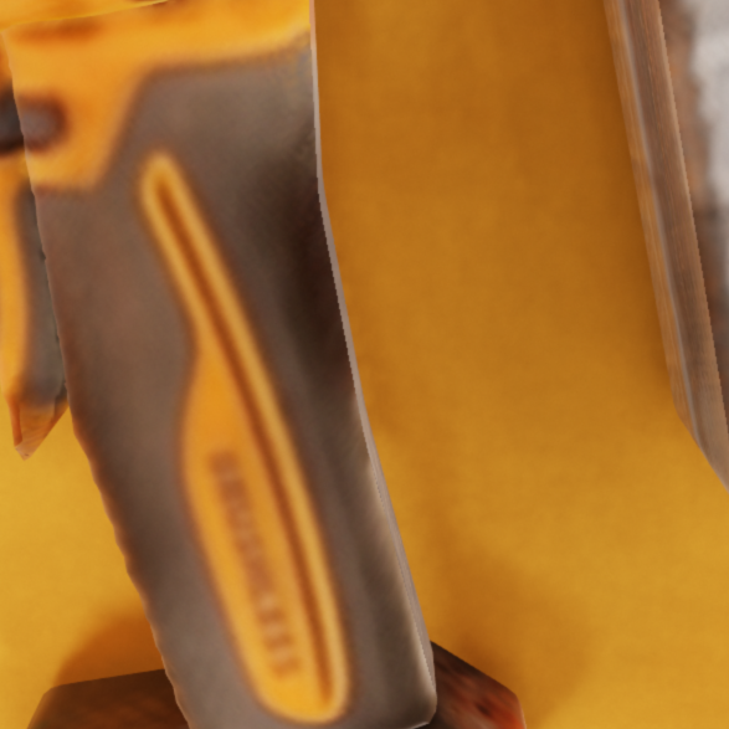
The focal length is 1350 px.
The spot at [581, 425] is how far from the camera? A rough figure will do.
That's 0.25m.
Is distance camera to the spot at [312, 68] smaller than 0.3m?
Yes
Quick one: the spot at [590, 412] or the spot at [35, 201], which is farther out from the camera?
My answer is the spot at [590, 412].
